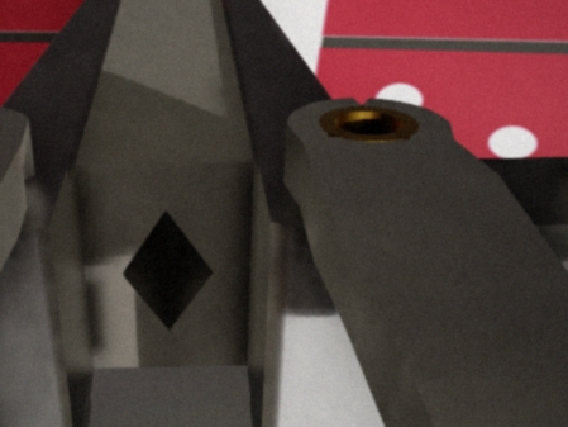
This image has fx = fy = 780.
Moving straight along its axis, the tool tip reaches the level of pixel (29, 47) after 1.3 inches.
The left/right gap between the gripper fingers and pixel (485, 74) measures 2.0 inches to the right.
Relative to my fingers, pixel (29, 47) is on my left.
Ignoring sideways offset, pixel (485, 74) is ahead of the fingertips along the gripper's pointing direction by 0.5 inches.
